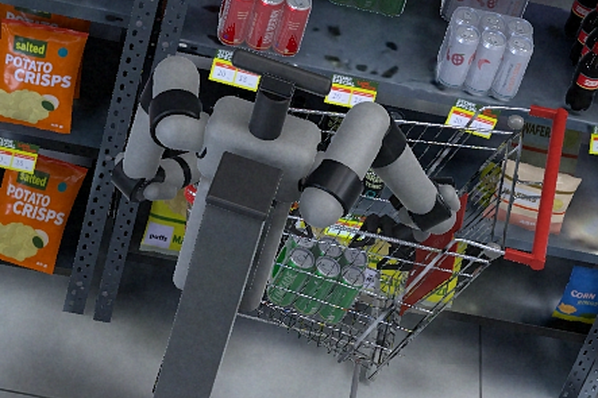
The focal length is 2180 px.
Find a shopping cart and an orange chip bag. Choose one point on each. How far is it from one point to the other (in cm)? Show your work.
Shopping cart: at (421, 278), depth ≈ 451.9 cm
Orange chip bag: at (31, 50), depth ≈ 467.1 cm
Gap across the image ≈ 96.0 cm
Depth gap = 467.1 - 451.9 = 15.2 cm
Straight-line distance = √(gap across the image² + depth gap²) = √(96.0² + 15.2²) = 97.2 cm
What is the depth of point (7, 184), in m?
4.96
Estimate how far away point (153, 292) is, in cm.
522.6
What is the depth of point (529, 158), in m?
4.99
